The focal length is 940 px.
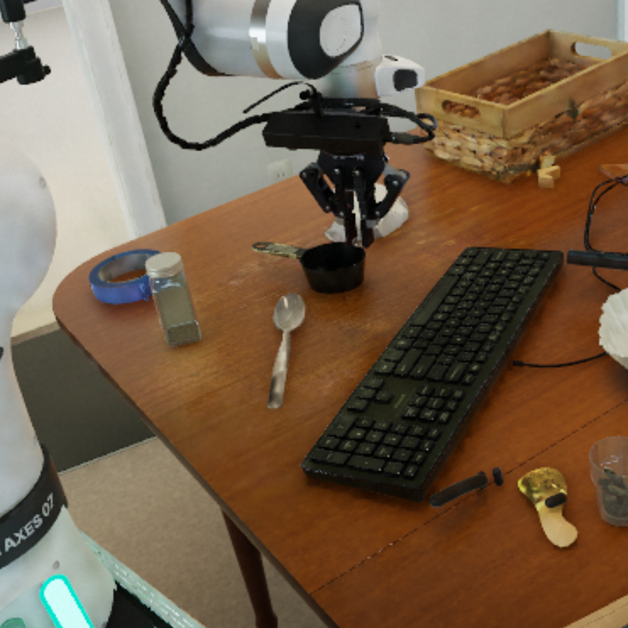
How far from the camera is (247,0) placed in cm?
92.3

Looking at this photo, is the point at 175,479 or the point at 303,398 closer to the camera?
the point at 303,398

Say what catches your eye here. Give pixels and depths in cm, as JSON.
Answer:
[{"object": "woven basket", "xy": [579, 99], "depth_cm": 141.3}, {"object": "black keyboard", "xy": [408, 430], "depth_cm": 91.3}, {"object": "blue tape roll", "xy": [121, 266], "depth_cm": 133.1}]

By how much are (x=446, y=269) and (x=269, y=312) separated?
23.2 cm

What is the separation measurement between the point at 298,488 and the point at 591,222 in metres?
0.60

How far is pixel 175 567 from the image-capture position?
6.222 ft

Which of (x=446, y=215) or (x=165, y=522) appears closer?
(x=446, y=215)

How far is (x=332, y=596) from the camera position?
77.6 centimetres

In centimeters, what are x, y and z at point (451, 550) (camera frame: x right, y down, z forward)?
(11.7, 20.2, 79.9)

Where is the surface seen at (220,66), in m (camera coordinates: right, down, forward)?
(-0.095, -0.253, 0.975)

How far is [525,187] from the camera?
137.8 centimetres

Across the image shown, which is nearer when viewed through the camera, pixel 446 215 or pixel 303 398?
pixel 303 398

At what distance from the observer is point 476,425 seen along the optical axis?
3.067 ft

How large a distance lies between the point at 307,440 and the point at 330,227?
1.400 feet

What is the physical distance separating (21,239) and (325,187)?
0.68m

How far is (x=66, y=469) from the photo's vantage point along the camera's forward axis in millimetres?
2208

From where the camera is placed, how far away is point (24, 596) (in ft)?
2.02

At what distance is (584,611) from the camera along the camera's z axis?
72.3 cm
